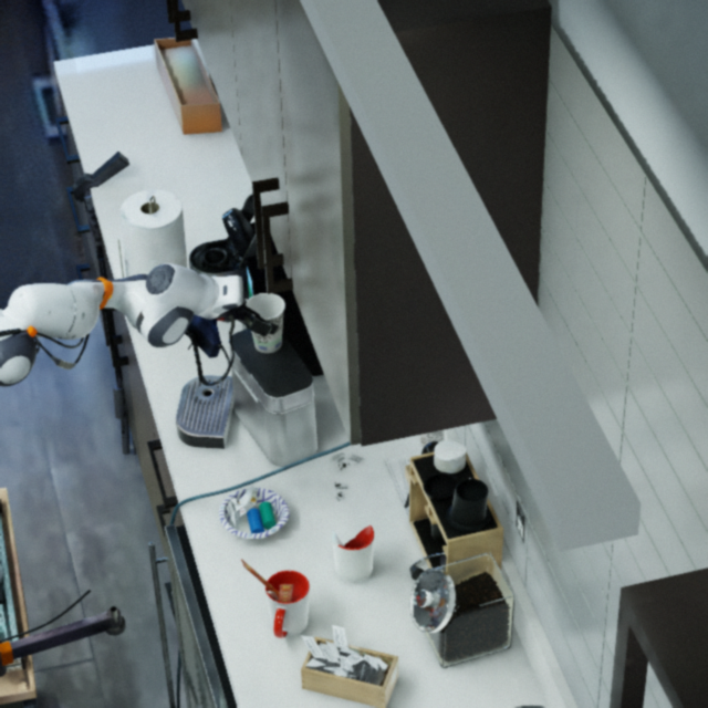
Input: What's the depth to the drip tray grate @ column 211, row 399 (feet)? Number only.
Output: 15.3
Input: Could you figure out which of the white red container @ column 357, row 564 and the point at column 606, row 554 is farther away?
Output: white red container @ column 357, row 564
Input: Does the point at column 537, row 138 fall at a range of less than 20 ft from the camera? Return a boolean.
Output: True
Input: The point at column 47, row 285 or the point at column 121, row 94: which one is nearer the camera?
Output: point at column 47, row 285
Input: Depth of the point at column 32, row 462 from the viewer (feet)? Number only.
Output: 19.1
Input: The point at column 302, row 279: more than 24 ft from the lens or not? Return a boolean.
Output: False
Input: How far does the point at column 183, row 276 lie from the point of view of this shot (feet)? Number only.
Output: 13.9
